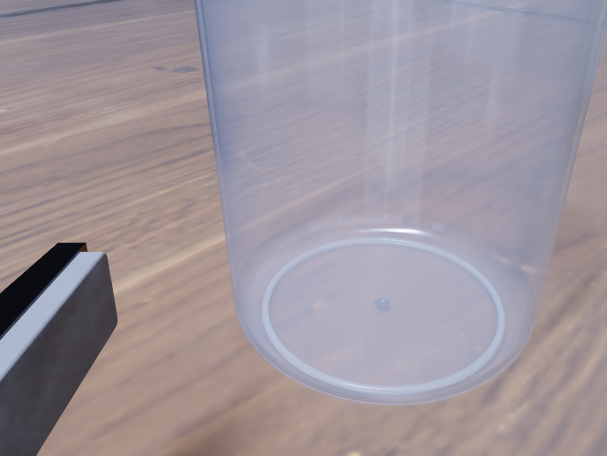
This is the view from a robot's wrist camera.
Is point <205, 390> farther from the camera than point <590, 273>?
No

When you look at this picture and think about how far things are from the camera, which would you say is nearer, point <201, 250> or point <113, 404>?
Point <113, 404>, I think.

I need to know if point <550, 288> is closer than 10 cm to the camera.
No

